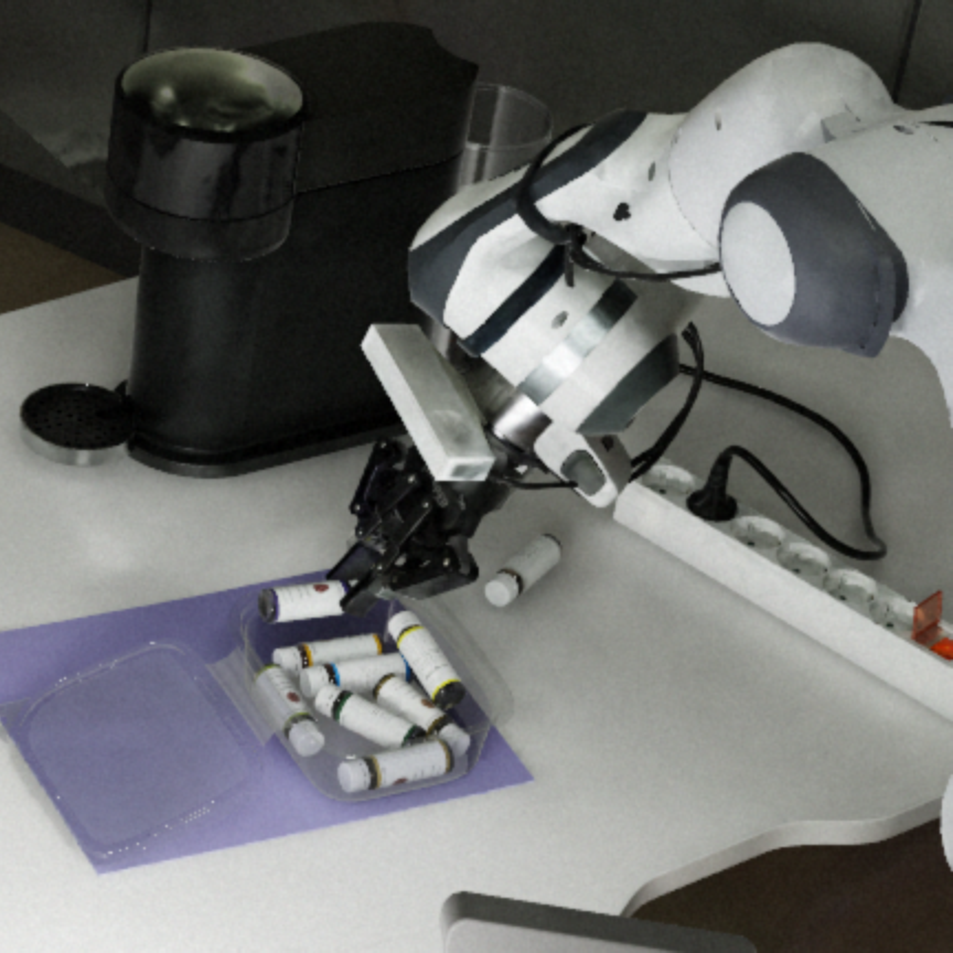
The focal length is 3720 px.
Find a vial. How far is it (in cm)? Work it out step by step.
Location: (327, 596)
Endpoints: (258, 607), (343, 596)
Size in pixels = √((343 - 258)² + (607 - 596)²) = 86 px
True size ≈ 5.9 cm
Distance from the camera = focal length × true size / size in pixels = 3720 × 5.9 / 86 = 255.2 cm
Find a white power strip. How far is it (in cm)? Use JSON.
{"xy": [762, 565], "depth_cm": 271.0}
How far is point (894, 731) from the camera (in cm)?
262.0
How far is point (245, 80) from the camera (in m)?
2.657
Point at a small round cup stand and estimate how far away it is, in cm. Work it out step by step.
Location: (62, 435)
Endpoints: (20, 416), (138, 433)
Size in pixels = √((138 - 20)² + (433 - 416)²) = 119 px
True size ≈ 8.9 cm
Distance from the camera = focal length × true size / size in pixels = 3720 × 8.9 / 119 = 278.2 cm
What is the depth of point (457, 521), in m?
2.494
